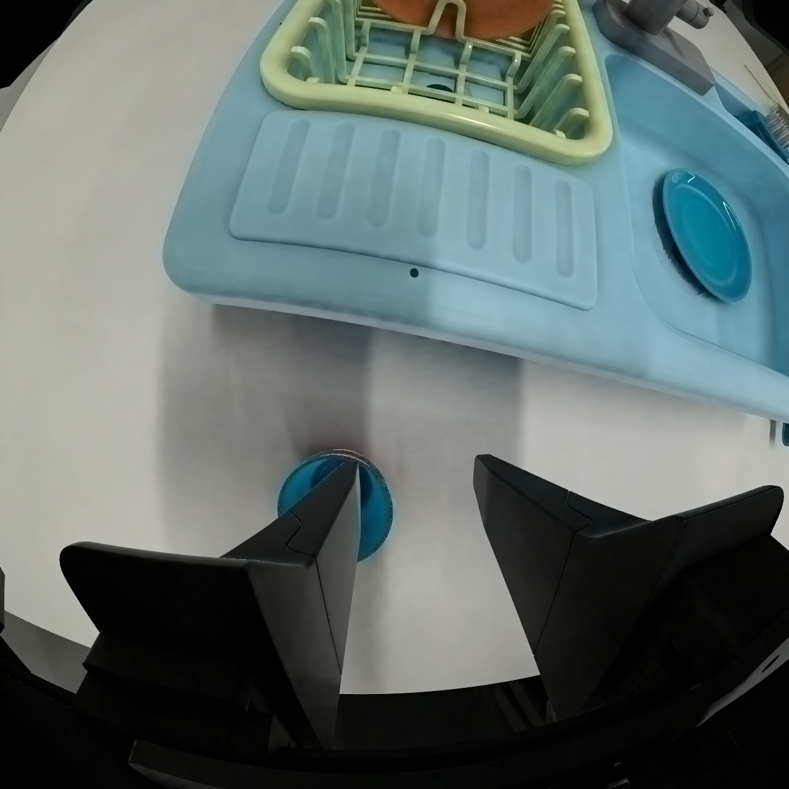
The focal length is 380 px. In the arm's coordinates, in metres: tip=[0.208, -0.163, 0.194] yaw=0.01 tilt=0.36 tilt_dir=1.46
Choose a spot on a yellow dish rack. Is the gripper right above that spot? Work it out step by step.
Yellow dish rack: at (383, 102)
Spot straight below the gripper: (390, 446)
Gap right in the picture ≈ -0.006 m
Gap up in the picture ≈ 0.119 m
Picture right, in the arm's axes = (cos(yaw), sin(yaw)) = (cos(0.01), sin(0.01)) = (1.000, 0.010)
Picture up, in the arm's axes = (-sin(yaw), cos(yaw)) = (-0.010, 1.000)
Move = gap right × picture right + gap up × picture up = -0.006 × (1.000, 0.010) + 0.119 × (-0.010, 1.000) = (-0.007, 0.119) m
Goal = tip + move = (0.208, -0.163) + (-0.007, 0.119) = (0.201, -0.044) m
Length of the move = √((-0.007)² + 0.119²) = 0.119 m
Lined up (within 0.02 m)? 0.119 ≥ 0.02, so no
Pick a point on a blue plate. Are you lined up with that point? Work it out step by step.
Blue plate: at (696, 217)
Spot straight below the gripper: (390, 446)
Gap right in the picture ≈ 0.211 m
Gap up in the picture ≈ 0.138 m
Picture right, in the arm's axes = (cos(yaw), sin(yaw)) = (cos(0.01), sin(0.01)) = (1.000, 0.010)
Picture up, in the arm's axes = (-sin(yaw), cos(yaw)) = (-0.010, 1.000)
Move = gap right × picture right + gap up × picture up = 0.211 × (1.000, 0.010) + 0.138 × (-0.010, 1.000) = (0.210, 0.140) m
Goal = tip + move = (0.208, -0.163) + (0.210, 0.140) = (0.418, -0.023) m
Length of the move = √(0.210² + 0.140²) = 0.252 m
Lined up (within 0.02 m)? 0.252 ≥ 0.02, so no
